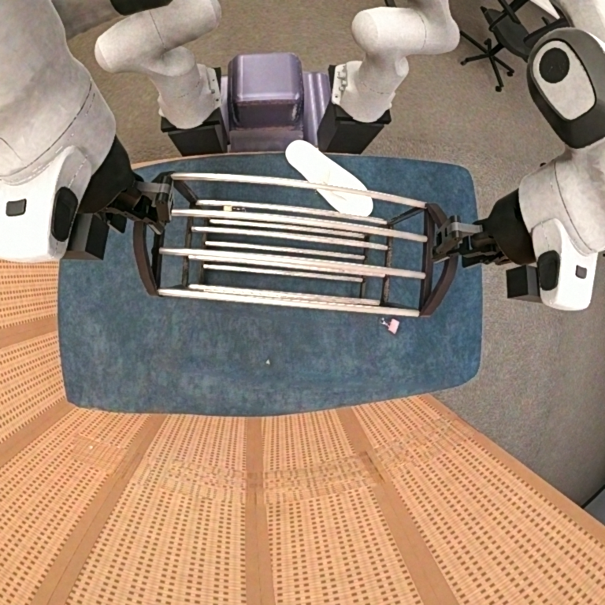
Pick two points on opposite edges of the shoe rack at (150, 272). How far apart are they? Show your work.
True size ≈ 17.9 cm
Edges: (291, 306), (300, 180)
Apparent size = √((300 - 291)² + (306 - 180)²) = 126 px
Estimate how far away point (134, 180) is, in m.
0.21
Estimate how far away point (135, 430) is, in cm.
97.6
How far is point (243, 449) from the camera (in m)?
1.08
